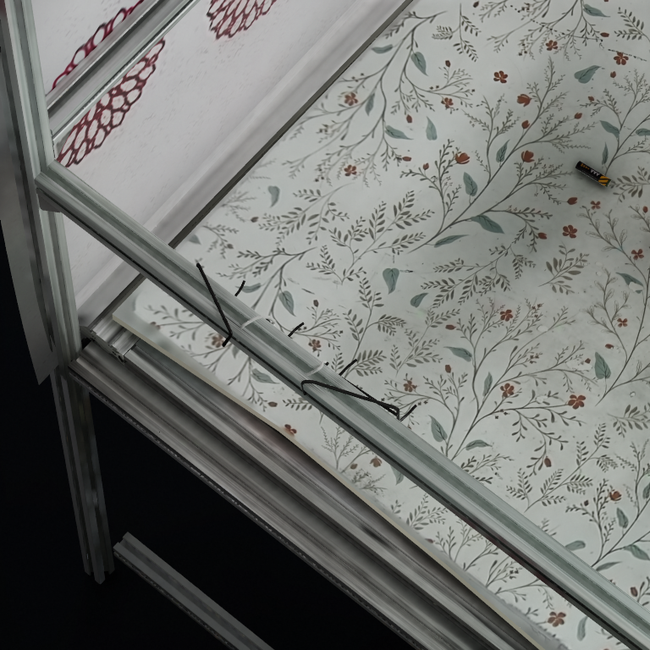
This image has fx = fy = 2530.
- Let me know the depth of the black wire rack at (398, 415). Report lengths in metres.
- 2.34 metres or so.
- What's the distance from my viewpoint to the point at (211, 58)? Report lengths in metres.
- It's 2.71 metres away.
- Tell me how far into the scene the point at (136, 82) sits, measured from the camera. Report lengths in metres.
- Approximately 2.58 metres.
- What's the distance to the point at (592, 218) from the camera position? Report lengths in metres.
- I'd estimate 2.84 metres.
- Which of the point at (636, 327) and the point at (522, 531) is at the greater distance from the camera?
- The point at (636, 327) is further.
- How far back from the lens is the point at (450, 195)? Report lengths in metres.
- Approximately 2.85 metres.
